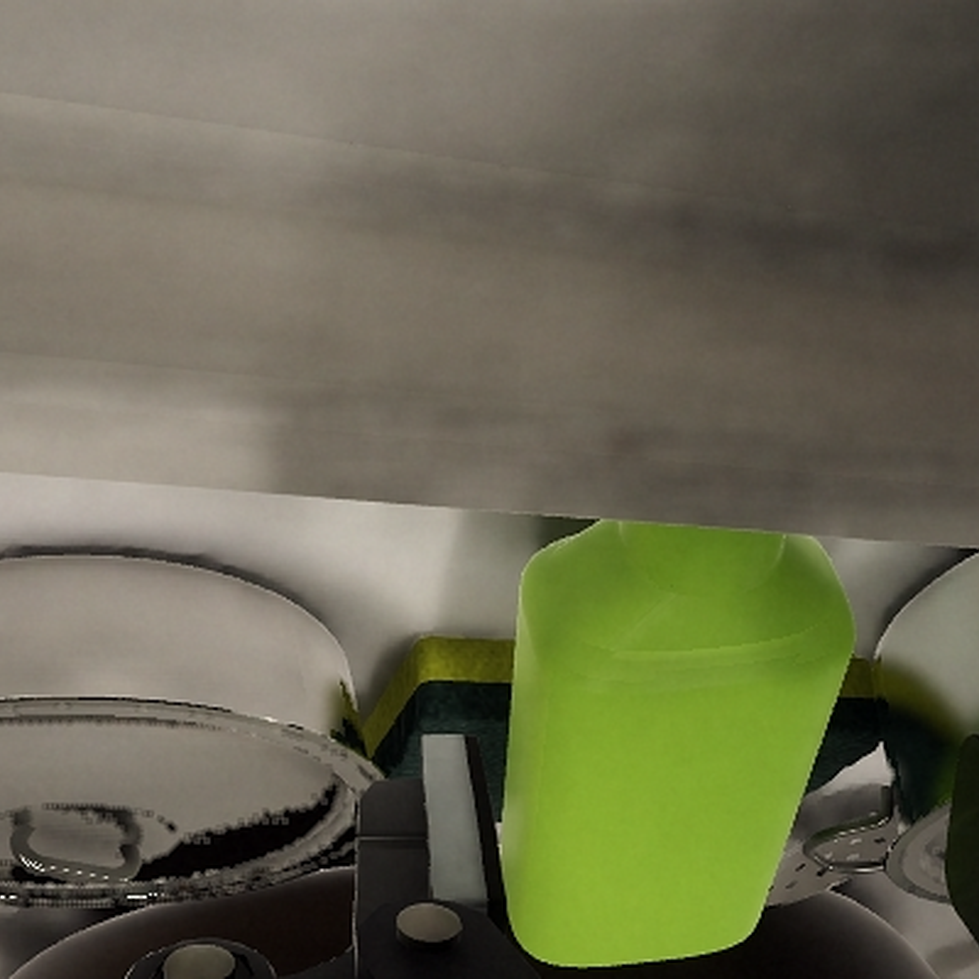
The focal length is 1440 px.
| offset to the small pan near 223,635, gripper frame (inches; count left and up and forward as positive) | 2, 0, 2 |
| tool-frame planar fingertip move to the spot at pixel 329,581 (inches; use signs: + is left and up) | 2, 0 |
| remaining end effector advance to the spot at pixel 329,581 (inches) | 2 |
